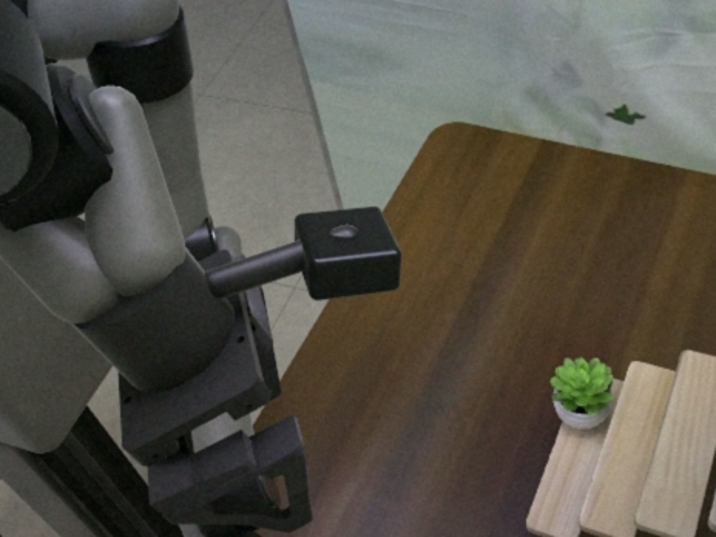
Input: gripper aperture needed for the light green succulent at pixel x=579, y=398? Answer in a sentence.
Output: A gripper closing on the light green succulent at pixel x=579, y=398 needs an opening of about 5.8 centimeters.
